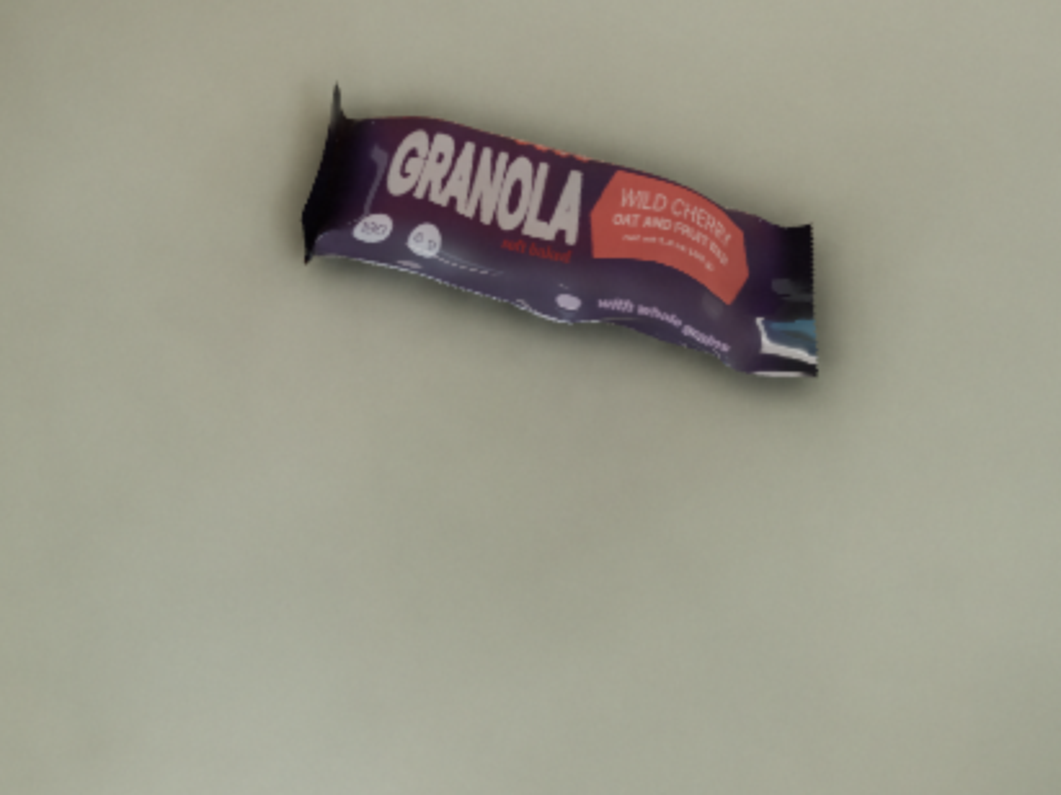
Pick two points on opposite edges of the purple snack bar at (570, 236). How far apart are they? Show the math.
Actual size ≈ 13.6 cm
Edges: (317, 173), (813, 297)
Size in pixels = √((813 − 317)² + (297 − 173)²) = 511 px
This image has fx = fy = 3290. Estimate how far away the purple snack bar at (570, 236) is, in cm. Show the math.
Distance = focal length × actual size / size in pixels = 3290 × 13.6 / 511 = 87.6 cm
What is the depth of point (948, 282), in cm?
86.6
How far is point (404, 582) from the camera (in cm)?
83.5
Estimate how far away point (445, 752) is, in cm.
81.4
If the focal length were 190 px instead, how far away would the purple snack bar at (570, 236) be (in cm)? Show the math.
Distance = focal length × actual size / size in pixels = 190 × 13.6 / 511 = 5.1 cm
